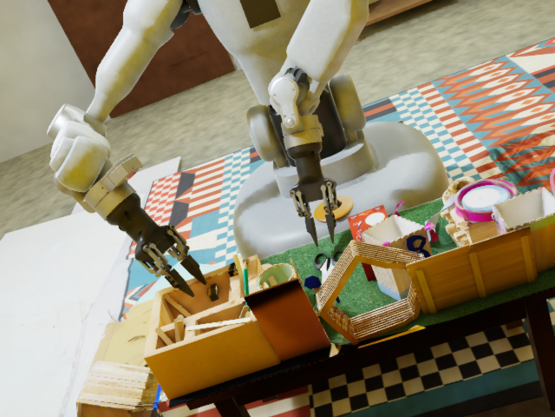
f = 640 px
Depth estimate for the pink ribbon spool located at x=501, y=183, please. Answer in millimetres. 1136 mm
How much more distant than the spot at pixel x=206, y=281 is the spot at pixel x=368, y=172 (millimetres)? 347 mm
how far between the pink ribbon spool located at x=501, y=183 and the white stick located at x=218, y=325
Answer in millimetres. 555 mm
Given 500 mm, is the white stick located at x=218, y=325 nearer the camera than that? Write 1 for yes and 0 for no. 0
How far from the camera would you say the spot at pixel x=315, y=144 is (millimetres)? 1243 mm
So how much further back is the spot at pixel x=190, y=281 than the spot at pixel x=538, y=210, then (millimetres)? 163 mm
